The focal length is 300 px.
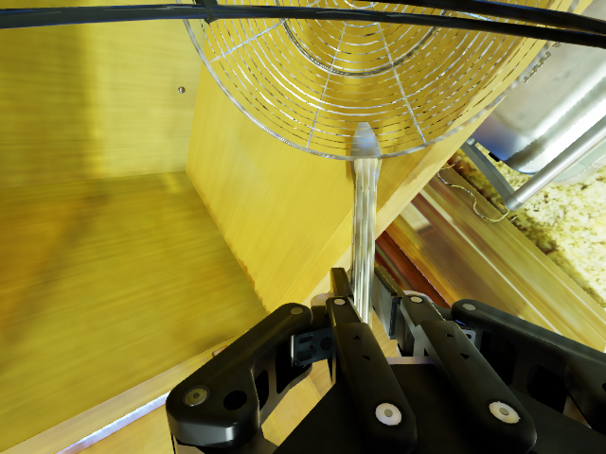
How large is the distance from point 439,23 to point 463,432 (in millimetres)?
108

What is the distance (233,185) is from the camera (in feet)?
1.20

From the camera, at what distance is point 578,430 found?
6.9 cm

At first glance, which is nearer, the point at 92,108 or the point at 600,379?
the point at 600,379

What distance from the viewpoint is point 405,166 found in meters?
0.19

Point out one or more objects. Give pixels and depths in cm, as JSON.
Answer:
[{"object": "wire strainer", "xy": [363, 208], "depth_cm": 13.7}]

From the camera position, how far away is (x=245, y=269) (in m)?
0.39

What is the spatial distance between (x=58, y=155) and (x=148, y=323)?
229mm

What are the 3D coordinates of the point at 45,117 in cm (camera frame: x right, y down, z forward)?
(-27.3, -11.6, 31.4)

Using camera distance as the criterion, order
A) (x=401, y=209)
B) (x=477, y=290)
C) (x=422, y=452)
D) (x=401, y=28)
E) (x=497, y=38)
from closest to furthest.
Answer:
(x=422, y=452) < (x=497, y=38) < (x=401, y=28) < (x=401, y=209) < (x=477, y=290)

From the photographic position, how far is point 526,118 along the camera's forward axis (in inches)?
16.56

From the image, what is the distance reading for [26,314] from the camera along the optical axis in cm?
27.5

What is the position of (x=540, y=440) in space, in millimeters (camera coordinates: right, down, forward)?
(53, 47, 66)

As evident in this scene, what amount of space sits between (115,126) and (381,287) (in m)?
0.38

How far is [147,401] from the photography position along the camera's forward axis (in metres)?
0.27

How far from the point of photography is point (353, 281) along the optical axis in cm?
14.9

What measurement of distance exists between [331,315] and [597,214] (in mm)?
621

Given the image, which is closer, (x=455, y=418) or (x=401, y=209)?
(x=455, y=418)
